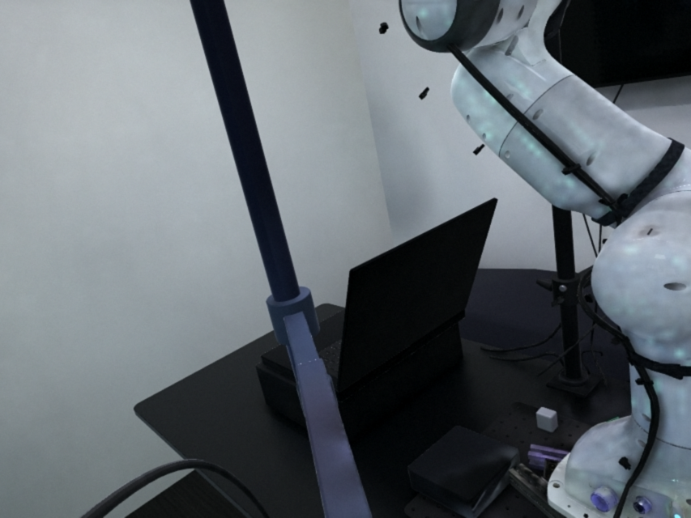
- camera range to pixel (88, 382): 5.7 feet.
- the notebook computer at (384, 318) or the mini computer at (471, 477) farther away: The notebook computer.
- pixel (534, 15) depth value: 1.8 feet.
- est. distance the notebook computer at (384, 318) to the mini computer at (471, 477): 0.9 feet.
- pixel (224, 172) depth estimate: 6.6 feet.
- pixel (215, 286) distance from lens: 6.7 feet.
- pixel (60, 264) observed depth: 5.4 feet.
